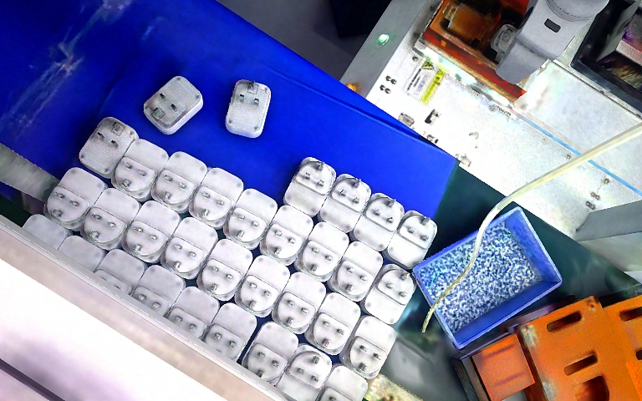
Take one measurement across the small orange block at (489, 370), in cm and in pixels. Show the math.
Physical size: about 9.8 cm
Endpoints: (461, 383), (524, 355)
Size in pixels = sqrt((524 - 461)^2 + (383 - 355)^2) = 69 px
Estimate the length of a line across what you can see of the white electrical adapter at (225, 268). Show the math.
Physical size: about 8.0 cm
Endpoints: (210, 295), (239, 244)
Size in pixels = sqrt((239 - 210)^2 + (295 - 244)^2) = 59 px
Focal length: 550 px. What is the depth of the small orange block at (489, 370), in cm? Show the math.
Distance = focal length * physical size / size in pixels = 550 * 9.8 / 69 = 78.1 cm
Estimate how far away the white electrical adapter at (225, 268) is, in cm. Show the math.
Distance = focal length * physical size / size in pixels = 550 * 8.0 / 59 = 74.6 cm
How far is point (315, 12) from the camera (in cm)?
170.5
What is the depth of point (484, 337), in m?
0.836
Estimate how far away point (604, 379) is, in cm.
78.3
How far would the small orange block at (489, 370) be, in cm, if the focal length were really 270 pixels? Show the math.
Distance = focal length * physical size / size in pixels = 270 * 9.8 / 69 = 38.3 cm
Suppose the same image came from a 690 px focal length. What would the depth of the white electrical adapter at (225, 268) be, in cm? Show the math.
Distance = focal length * physical size / size in pixels = 690 * 8.0 / 59 = 93.6 cm
